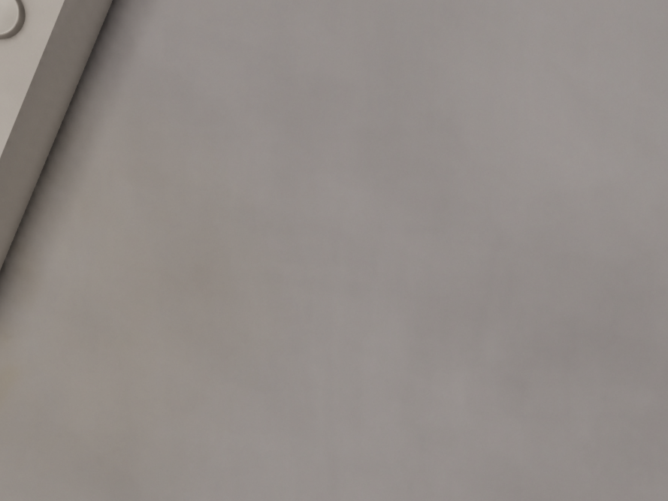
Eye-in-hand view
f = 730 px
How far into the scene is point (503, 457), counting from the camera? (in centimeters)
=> approx. 26.9 centimeters
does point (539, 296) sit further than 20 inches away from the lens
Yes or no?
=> no
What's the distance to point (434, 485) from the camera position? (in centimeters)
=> approx. 27.0 centimeters
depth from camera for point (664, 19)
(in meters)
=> approx. 0.254 meters
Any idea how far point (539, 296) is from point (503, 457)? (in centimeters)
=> approx. 6.3 centimeters
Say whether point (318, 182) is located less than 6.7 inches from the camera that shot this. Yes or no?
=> no
